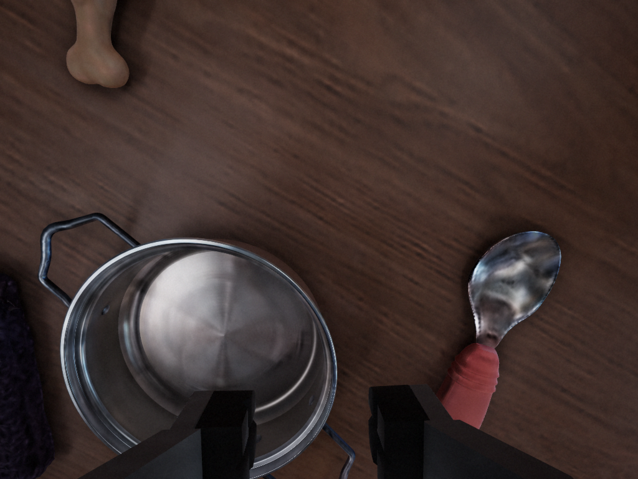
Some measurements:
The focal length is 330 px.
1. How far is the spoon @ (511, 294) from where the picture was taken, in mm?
That's 139 mm.
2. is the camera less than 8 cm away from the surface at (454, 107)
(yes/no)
No.
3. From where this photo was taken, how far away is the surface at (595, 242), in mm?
Roughly 136 mm.
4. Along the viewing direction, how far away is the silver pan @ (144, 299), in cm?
The silver pan @ (144, 299) sits about 14.5 cm away.
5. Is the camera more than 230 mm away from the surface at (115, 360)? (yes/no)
No.
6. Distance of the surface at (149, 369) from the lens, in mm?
Its depth is about 153 mm.
